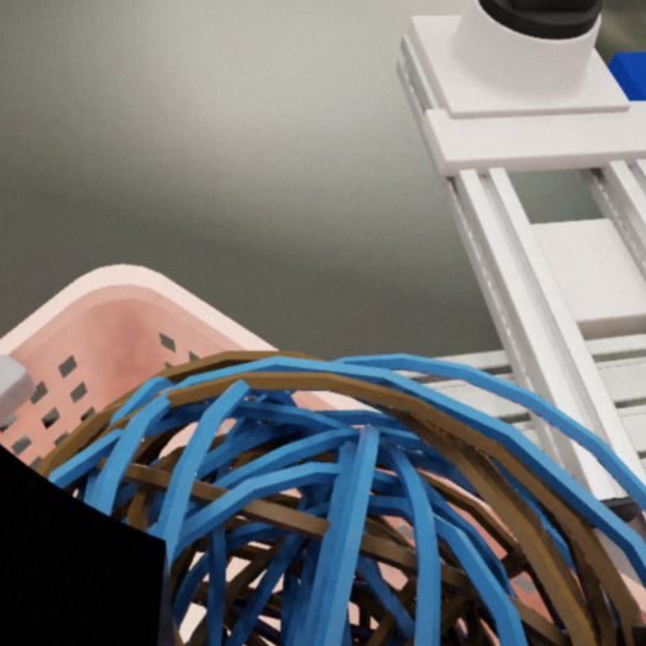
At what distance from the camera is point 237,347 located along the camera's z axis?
0.278m

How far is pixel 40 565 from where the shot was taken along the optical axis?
0.017 m

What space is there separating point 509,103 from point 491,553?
40.4 cm

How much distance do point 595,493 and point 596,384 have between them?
0.058 m

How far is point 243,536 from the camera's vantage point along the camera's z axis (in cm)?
9.2

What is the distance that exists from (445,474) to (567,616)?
0.096ft

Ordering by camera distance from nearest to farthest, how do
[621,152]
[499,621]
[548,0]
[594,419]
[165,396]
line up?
[499,621] < [165,396] < [594,419] < [548,0] < [621,152]

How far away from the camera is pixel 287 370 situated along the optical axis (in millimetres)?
86

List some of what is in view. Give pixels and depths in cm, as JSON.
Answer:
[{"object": "blue-brown wire ball", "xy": [266, 437], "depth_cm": 9.4}]

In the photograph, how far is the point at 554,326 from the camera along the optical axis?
1.212 ft

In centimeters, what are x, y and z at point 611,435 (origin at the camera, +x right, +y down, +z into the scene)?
(13.4, 5.2, 32.6)

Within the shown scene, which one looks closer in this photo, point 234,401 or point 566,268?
point 234,401

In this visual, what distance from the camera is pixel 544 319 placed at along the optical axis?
0.374 m

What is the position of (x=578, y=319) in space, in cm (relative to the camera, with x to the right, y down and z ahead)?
(14.3, -0.2, 39.2)

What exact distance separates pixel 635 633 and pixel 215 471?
5.2 cm

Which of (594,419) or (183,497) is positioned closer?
(183,497)

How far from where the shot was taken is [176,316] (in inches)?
11.41

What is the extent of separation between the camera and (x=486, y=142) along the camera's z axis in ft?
1.403
